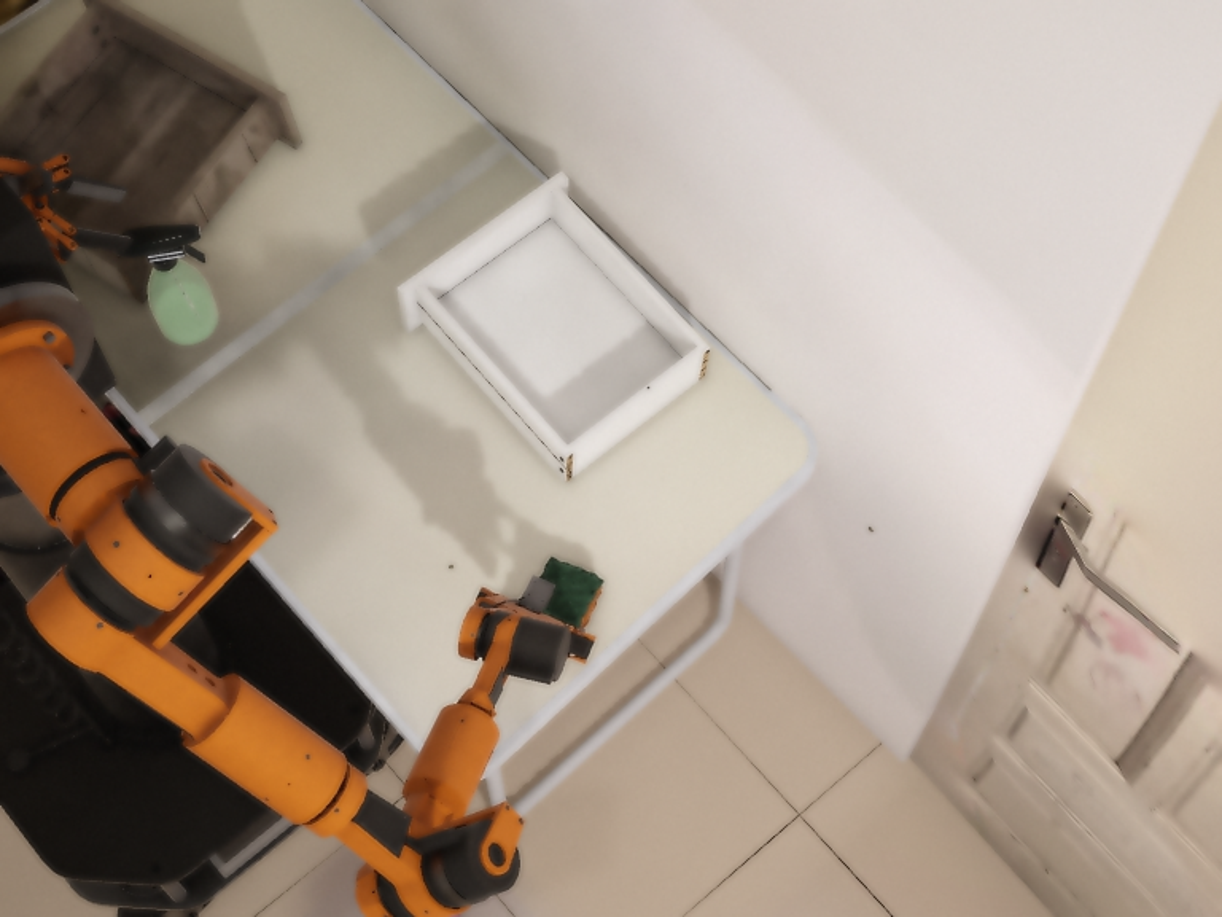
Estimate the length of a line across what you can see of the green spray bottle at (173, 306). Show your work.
Actual size ≈ 7.4 cm
Endpoints: (153, 314), (211, 292)
Size in the image = √((211 − 153)² + (314 − 292)²) = 62 px
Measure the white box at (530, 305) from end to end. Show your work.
Actual size ≈ 30.8 cm
Endpoints: (471, 234), (634, 429)
Size in the image = √((634 − 471)² + (429 − 234)²) = 254 px
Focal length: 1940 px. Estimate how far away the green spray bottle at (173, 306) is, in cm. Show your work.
Distance from the camera = focal length × actual size / size in the image = 1940 × 7.4 / 62 = 231.5 cm
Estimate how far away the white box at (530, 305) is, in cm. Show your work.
Distance from the camera = focal length × actual size / size in the image = 1940 × 30.8 / 254 = 235.2 cm
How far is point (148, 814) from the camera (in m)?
2.420
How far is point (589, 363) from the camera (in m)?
2.351
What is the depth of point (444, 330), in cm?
231.8
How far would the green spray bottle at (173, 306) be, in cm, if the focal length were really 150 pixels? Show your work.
Distance from the camera = focal length × actual size / size in the image = 150 × 7.4 / 62 = 17.9 cm
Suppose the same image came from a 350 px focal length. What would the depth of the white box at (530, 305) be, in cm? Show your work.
Distance from the camera = focal length × actual size / size in the image = 350 × 30.8 / 254 = 42.4 cm
